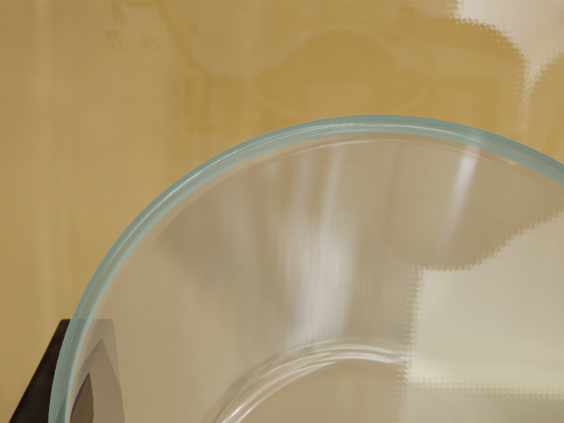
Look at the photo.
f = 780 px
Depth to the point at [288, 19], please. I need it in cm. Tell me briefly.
Seen from the camera, the point at [288, 19] lies at a depth of 20.4 centimeters.
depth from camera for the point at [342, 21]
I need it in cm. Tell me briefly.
From the viewpoint of this photo, the point at [342, 21] is 20.4 centimeters away.
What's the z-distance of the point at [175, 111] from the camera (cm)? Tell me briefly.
The camera is separated from the point at [175, 111] by 21.3 centimeters.
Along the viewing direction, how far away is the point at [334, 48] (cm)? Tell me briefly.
The point at [334, 48] sits 20.6 centimeters from the camera.
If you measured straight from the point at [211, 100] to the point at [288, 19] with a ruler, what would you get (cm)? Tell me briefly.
Going straight from the point at [211, 100] to the point at [288, 19] covers 3.0 centimeters.
